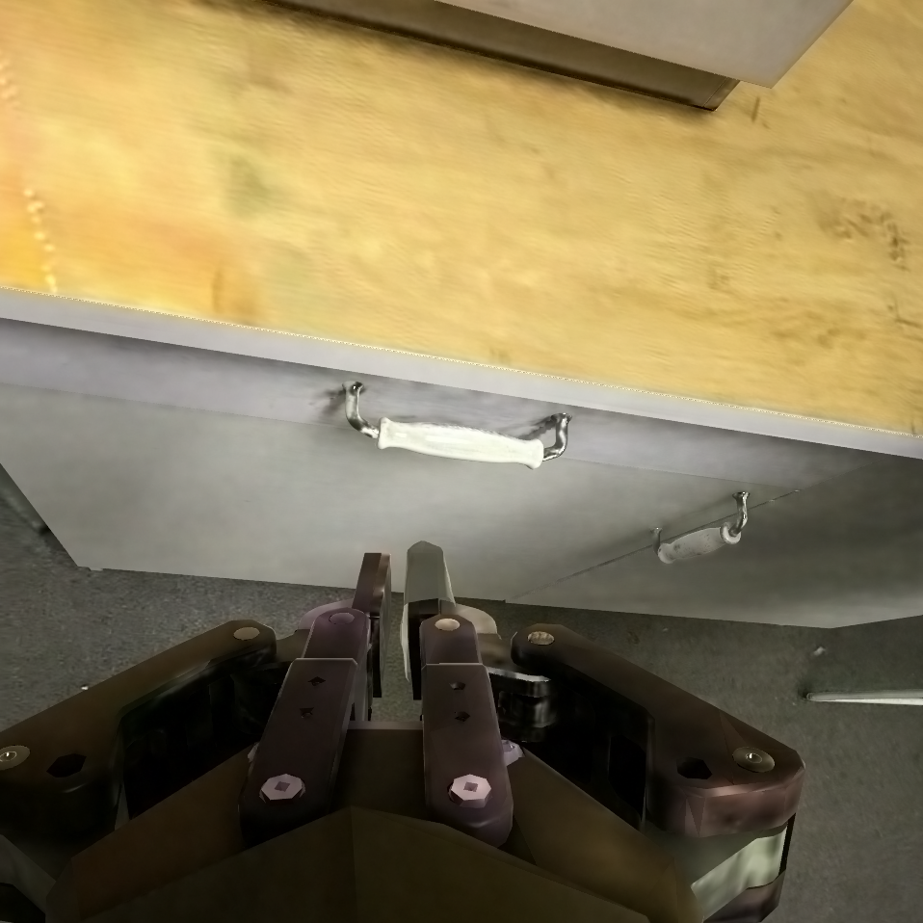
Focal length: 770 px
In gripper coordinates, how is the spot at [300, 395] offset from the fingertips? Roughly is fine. Left 7 cm, then up 0 cm, then forward 26 cm.
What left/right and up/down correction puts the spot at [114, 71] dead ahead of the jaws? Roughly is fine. Left 14 cm, then up 17 cm.
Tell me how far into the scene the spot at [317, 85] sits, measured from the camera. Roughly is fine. 39 cm.
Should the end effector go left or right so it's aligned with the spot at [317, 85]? Left.
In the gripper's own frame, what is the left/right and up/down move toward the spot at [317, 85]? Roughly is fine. Left 5 cm, then up 17 cm.
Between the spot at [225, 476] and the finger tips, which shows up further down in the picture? The finger tips.
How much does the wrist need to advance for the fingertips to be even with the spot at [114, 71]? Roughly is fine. 20 cm.
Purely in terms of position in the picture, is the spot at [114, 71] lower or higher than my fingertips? Higher.
